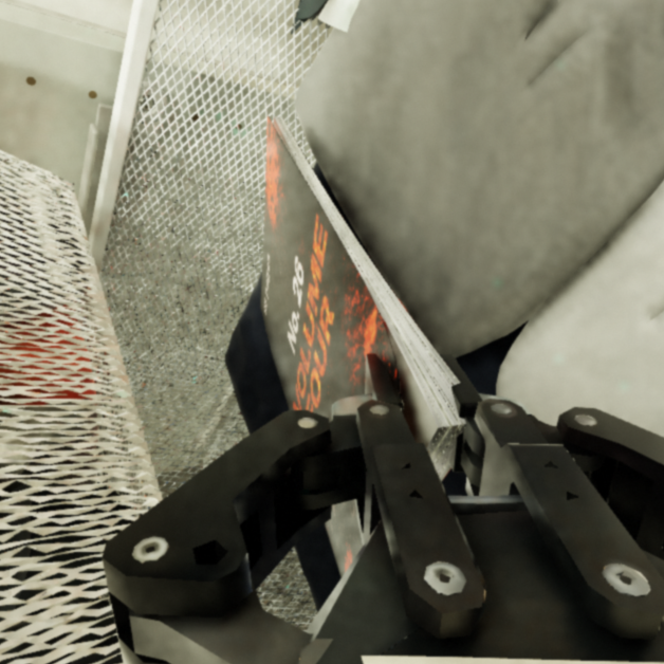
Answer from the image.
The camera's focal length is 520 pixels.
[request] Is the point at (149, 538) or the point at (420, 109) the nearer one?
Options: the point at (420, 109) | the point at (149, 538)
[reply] the point at (149, 538)
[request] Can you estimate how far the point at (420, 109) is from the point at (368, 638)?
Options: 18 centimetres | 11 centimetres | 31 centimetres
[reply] 18 centimetres
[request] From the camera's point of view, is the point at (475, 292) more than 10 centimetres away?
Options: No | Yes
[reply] Yes
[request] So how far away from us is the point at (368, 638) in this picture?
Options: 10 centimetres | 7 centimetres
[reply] 7 centimetres
